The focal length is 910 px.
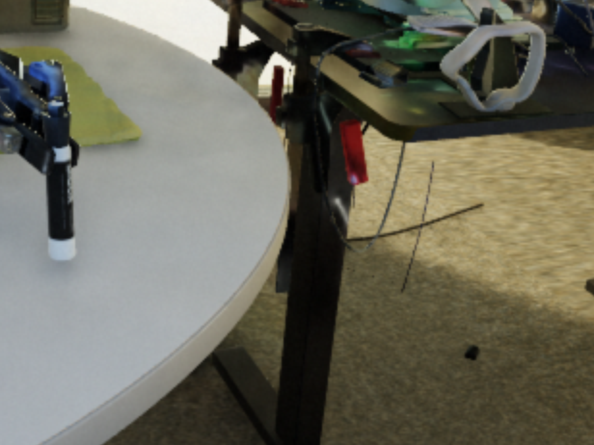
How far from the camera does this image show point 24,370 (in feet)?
2.050

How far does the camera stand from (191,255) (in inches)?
30.76

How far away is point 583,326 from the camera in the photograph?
2.097 metres

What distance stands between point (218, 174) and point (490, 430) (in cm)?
101.2

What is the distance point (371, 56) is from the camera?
1.143 meters

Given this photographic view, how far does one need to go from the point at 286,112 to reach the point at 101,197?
0.338 metres

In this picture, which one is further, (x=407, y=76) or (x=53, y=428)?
(x=407, y=76)

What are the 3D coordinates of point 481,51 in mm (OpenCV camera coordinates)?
(202, -190, 993)

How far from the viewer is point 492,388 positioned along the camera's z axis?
1849mm

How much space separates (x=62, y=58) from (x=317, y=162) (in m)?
0.323

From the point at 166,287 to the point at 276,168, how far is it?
266 mm

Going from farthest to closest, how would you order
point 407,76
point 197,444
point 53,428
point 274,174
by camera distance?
point 197,444 > point 407,76 > point 274,174 > point 53,428

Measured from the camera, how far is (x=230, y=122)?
3.506 ft

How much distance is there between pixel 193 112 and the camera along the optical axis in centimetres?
108.4

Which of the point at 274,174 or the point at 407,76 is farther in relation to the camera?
the point at 407,76

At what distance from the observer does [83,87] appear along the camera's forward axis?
109.8 centimetres

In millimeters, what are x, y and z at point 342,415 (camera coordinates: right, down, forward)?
(87, 369, 1743)

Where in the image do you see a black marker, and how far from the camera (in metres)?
[60,247], 0.727 metres
